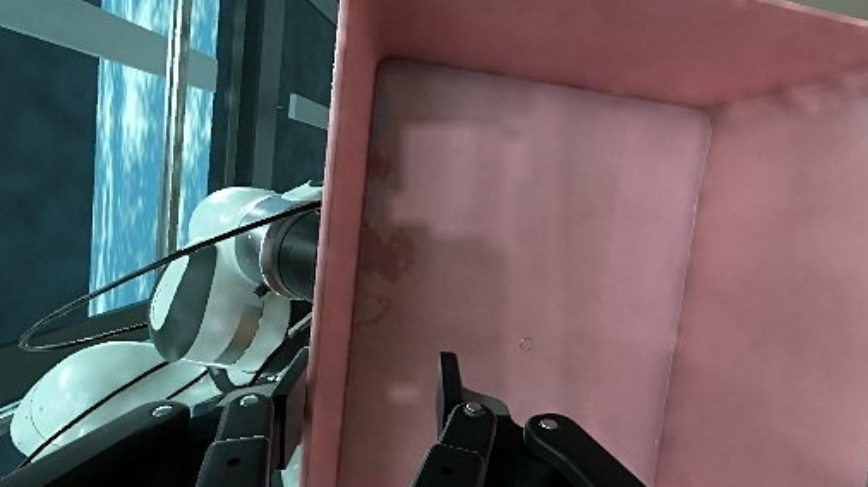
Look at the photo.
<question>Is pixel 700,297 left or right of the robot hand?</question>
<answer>Right.</answer>
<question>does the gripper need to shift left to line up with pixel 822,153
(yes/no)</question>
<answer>No.</answer>
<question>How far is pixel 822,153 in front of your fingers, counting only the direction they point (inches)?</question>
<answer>2.1 in.</answer>
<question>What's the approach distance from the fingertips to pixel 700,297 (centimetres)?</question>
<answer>10.1 cm.</answer>
